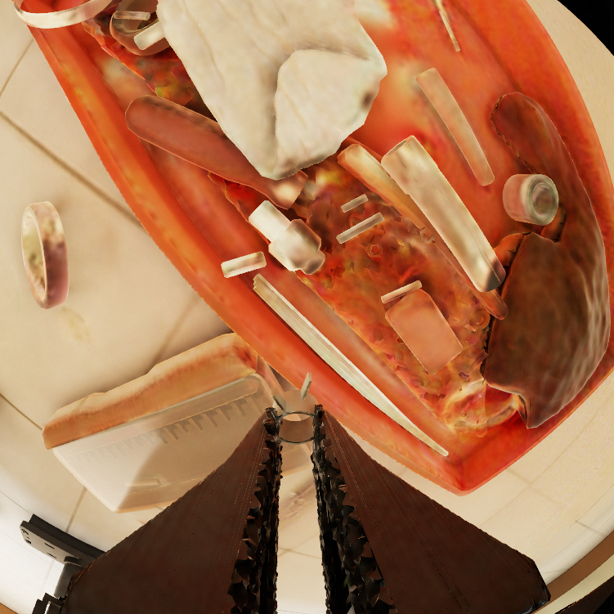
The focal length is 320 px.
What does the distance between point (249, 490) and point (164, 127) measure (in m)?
0.125

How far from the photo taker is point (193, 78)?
0.093 meters

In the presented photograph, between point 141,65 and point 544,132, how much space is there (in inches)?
8.26

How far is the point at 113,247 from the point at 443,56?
21.1 centimetres

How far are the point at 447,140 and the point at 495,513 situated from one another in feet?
1.308

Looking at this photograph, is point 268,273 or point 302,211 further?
point 268,273

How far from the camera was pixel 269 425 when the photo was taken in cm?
7.3

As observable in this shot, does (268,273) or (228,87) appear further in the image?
(268,273)

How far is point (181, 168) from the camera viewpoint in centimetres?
13.8

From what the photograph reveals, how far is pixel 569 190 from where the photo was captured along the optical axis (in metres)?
0.139

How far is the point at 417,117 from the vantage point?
13.9cm

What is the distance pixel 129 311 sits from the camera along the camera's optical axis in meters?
0.163

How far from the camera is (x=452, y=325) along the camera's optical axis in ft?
0.508

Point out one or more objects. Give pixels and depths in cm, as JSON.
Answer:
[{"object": "long socket", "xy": [458, 233], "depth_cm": 10.9}, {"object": "dark cloth pouch", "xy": [557, 280], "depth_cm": 13.0}, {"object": "reddish rectangular block", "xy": [419, 333], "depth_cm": 13.9}, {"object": "mottled tape ring", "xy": [51, 280], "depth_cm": 11.4}]

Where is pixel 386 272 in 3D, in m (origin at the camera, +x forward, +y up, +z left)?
(0.138, 0.015, -0.035)

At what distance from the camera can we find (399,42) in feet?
0.404

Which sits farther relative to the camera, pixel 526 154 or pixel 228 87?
pixel 526 154

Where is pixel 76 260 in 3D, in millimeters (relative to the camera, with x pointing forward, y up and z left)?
(149, 27, 133)
